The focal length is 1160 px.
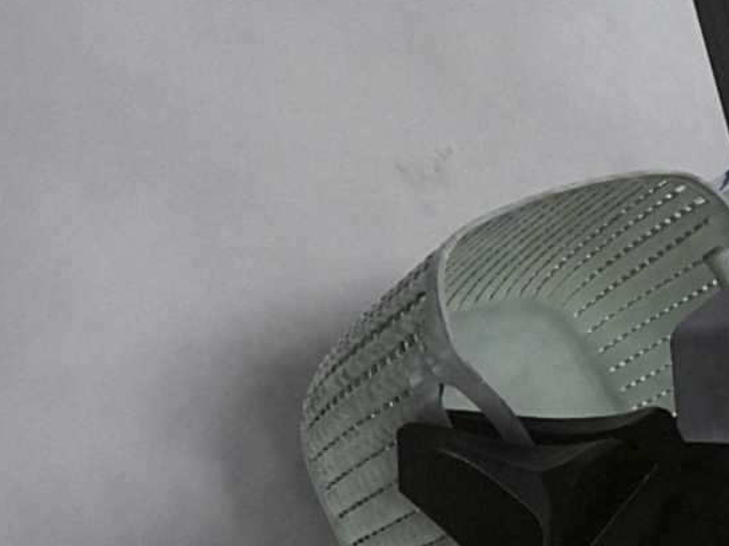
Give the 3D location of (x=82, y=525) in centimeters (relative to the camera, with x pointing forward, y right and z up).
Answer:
(39.7, -9.5, -8.5)

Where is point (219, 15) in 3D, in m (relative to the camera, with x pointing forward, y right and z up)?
(0.566, -0.070, 0.124)

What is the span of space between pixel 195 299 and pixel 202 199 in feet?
0.17

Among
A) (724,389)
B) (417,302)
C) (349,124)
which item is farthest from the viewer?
(349,124)

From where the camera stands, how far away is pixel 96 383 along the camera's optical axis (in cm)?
42.7

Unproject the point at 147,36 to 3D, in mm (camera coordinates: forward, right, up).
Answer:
(528, -97, 106)

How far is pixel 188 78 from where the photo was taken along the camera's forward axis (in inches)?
20.94

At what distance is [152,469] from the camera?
42.4 cm

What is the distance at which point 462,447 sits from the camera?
0.997ft

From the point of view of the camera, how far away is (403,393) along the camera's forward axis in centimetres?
33.3

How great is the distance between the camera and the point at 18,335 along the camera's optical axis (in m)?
0.42

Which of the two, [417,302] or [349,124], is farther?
[349,124]

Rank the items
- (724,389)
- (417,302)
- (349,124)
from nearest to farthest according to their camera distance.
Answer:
1. (724,389)
2. (417,302)
3. (349,124)

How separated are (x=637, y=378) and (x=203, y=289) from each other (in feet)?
0.63

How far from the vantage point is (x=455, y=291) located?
1.480 ft

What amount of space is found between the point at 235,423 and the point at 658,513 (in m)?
0.23

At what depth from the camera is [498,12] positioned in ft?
2.41

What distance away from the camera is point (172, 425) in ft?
1.44

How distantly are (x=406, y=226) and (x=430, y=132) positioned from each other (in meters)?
0.07

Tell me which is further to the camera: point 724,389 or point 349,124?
point 349,124

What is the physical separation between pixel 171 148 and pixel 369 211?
0.11 meters

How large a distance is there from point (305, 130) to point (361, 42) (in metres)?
0.09
